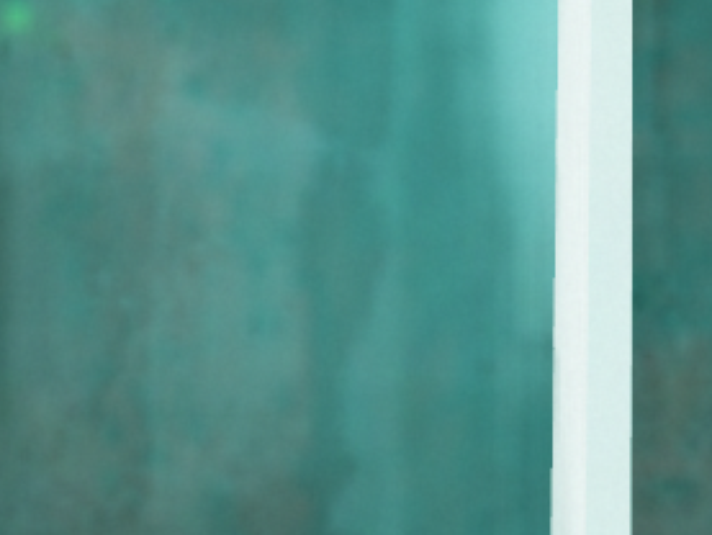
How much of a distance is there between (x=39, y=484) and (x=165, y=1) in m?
0.046

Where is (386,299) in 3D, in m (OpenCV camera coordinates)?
(0.003, 0.003, 0.161)

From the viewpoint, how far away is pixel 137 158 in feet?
0.541

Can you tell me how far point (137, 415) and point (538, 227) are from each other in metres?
0.040

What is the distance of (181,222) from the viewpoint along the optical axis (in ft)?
0.536

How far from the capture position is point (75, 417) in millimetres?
161

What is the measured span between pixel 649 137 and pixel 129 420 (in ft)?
0.174

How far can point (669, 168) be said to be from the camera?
0.527 feet

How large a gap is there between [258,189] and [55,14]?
26 millimetres

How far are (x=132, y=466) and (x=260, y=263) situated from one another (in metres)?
0.021

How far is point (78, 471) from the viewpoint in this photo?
0.526 ft

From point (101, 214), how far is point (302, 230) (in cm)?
1.9

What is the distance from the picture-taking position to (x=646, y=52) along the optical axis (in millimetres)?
163

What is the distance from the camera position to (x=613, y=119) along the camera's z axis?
84mm

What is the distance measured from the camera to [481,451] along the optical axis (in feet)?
0.517

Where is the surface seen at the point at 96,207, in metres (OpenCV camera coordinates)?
(-0.024, -0.006, 0.164)

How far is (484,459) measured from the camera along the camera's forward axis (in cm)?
15.8

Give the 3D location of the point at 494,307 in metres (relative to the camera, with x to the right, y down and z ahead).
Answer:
(0.012, 0.004, 0.160)
